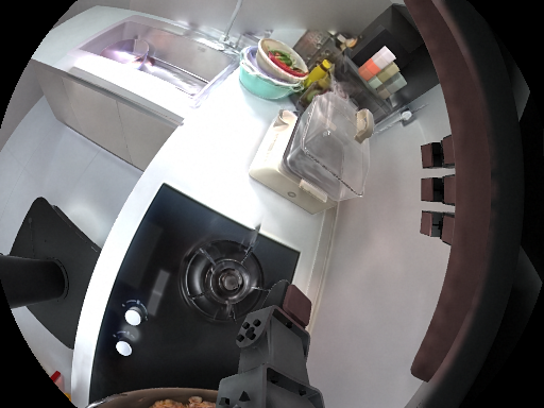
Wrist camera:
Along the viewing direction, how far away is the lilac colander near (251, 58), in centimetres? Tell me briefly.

Measured from the camera, the lilac colander near (251, 58) is 67.2cm away.

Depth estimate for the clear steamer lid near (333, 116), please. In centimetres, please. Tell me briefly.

The z-distance from the camera to the clear steamer lid near (333, 116) is 40.3cm.

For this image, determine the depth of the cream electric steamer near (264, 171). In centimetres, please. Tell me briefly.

The cream electric steamer near (264, 171) has a depth from the camera of 53.1cm.

